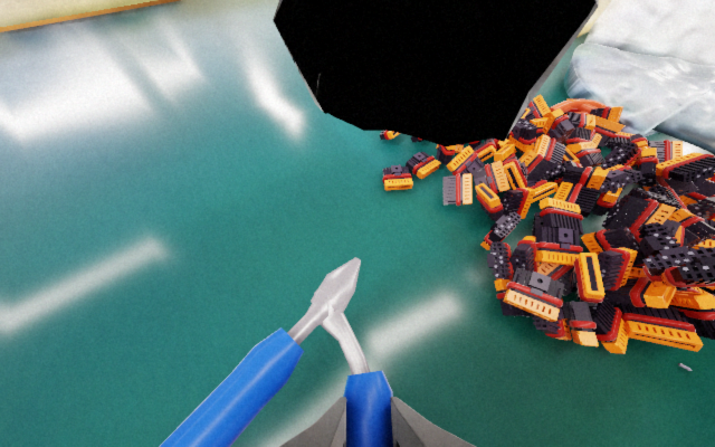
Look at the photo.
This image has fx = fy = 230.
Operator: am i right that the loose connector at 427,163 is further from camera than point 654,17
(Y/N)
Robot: N
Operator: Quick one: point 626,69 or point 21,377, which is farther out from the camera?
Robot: point 626,69
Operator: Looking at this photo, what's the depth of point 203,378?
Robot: 180 millimetres
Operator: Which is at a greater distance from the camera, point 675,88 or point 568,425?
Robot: point 675,88
